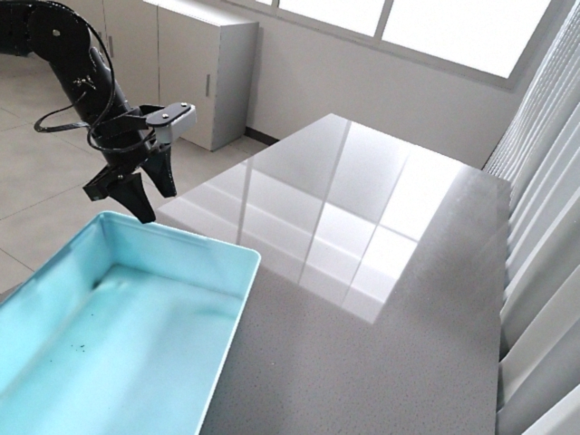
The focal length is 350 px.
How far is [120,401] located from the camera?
0.409m

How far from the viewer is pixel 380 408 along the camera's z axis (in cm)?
46.9

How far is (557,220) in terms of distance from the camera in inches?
24.17

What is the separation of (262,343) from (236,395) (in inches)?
3.26

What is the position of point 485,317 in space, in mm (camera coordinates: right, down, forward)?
(353, 181, 640)

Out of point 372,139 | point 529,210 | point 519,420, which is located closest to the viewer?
point 519,420

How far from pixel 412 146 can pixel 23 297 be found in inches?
45.11

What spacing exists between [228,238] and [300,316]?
0.207m

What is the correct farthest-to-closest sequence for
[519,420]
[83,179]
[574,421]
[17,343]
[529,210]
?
1. [83,179]
2. [529,210]
3. [519,420]
4. [17,343]
5. [574,421]

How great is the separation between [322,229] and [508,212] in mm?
586

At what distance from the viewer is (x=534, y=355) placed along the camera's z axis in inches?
20.15

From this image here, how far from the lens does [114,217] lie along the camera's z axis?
1.688 ft

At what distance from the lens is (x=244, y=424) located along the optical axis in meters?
0.420

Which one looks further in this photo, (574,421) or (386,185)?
(386,185)

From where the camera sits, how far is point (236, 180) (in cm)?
83.0

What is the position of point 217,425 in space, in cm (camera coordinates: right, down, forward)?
(-8.5, 24.3, 41.3)

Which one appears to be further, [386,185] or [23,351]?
[386,185]

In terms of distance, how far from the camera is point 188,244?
0.518 metres

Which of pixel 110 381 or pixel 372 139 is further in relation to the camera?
pixel 372 139

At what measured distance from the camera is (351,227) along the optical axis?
0.774m

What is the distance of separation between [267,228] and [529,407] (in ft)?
1.603

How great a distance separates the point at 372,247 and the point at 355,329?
0.711 ft

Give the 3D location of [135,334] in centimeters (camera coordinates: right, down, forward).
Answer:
(-20.8, 15.8, 47.7)
